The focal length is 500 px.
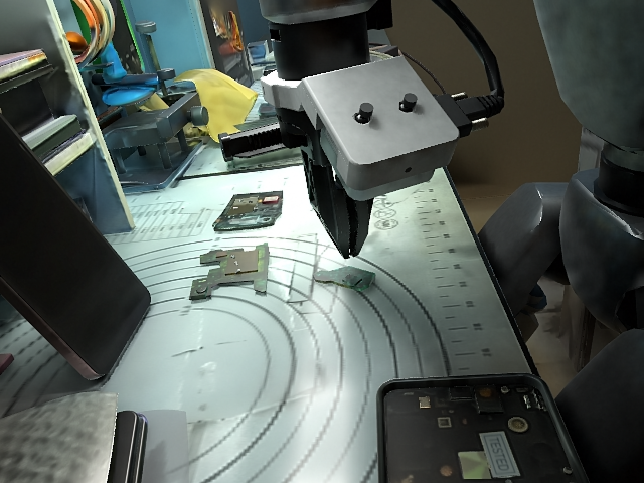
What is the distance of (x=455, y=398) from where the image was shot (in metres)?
0.221

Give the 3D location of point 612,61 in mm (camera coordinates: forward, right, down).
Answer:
(277, 160, -99)

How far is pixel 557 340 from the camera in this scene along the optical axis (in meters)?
1.290

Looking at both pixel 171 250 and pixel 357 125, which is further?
pixel 171 250

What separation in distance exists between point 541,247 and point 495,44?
1509 mm

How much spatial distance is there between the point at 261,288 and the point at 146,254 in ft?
0.406

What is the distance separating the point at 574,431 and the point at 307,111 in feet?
0.903

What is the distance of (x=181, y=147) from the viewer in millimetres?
601

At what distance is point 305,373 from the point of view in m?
0.256

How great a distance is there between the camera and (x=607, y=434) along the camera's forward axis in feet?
1.013

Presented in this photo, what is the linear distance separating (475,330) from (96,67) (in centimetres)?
44.3

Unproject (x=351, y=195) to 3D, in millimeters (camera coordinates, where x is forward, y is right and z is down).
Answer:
(215, 13, -20)

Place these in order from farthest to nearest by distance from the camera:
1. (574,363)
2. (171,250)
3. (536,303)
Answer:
(574,363)
(536,303)
(171,250)

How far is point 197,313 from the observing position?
0.316 meters

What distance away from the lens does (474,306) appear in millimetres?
283

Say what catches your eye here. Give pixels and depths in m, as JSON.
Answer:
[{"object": "dark grey clamp", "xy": [135, 171], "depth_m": 0.559}, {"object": "green circuit board", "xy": [338, 277], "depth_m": 0.323}, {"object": "black display panel", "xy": [97, 319], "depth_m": 0.281}, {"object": "green motherboard", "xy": [258, 263], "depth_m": 0.354}]

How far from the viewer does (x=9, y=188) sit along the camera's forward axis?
0.861 ft

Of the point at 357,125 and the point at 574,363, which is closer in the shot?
the point at 357,125
